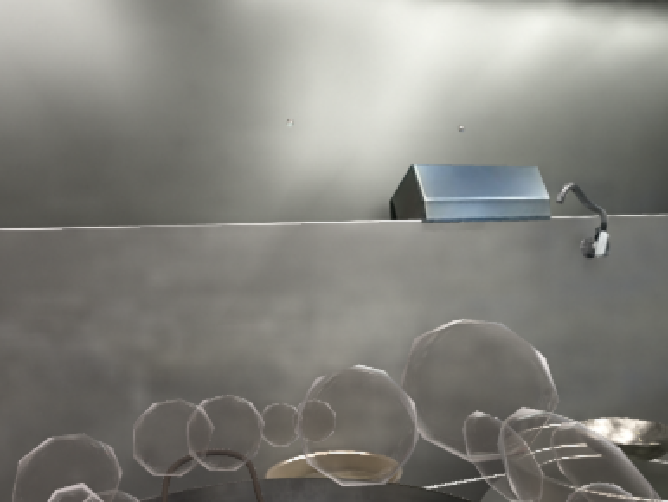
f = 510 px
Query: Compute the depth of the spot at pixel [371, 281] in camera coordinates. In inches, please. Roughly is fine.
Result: 34
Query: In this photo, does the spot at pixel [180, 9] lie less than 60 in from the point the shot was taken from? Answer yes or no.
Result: Yes
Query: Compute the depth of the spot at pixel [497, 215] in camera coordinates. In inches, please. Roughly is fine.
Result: 37
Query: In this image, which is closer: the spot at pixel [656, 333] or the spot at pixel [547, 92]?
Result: spot at pixel [656, 333]
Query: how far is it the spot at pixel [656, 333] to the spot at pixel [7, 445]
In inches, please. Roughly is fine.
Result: 45
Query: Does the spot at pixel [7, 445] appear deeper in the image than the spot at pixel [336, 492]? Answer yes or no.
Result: Yes
